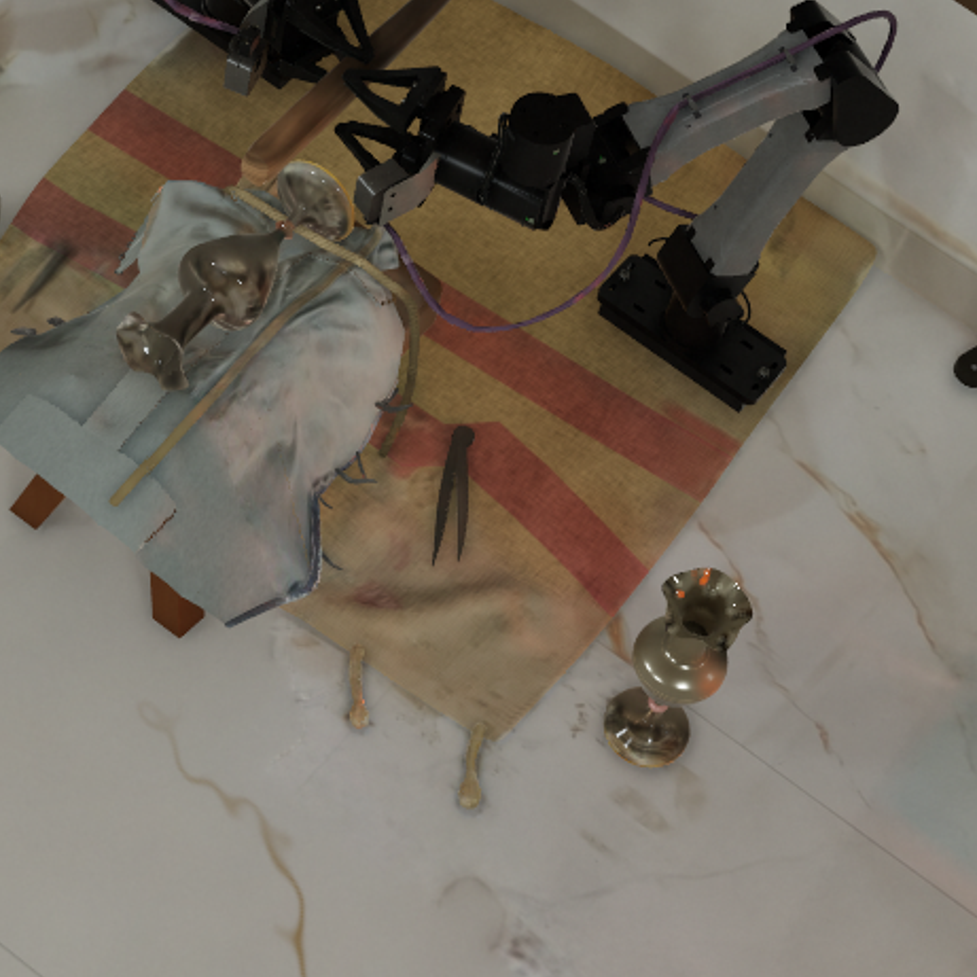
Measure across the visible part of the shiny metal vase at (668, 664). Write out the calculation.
Real size ≈ 8.5 cm
Endpoints: (633, 647), (719, 688)
Size in pixels = √((719 − 633)² + (688 − 647)²) = 95 px
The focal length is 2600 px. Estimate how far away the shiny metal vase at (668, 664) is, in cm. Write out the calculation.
Distance from the camera = focal length × real size ÷ size in pixels = 2600 × 8.5 ÷ 95 = 232.6 cm
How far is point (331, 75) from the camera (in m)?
2.269
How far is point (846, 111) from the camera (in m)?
2.309
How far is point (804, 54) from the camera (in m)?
2.279
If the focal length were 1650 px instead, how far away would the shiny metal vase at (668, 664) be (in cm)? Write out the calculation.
Distance from the camera = focal length × real size ÷ size in pixels = 1650 × 8.5 ÷ 95 = 147.6 cm
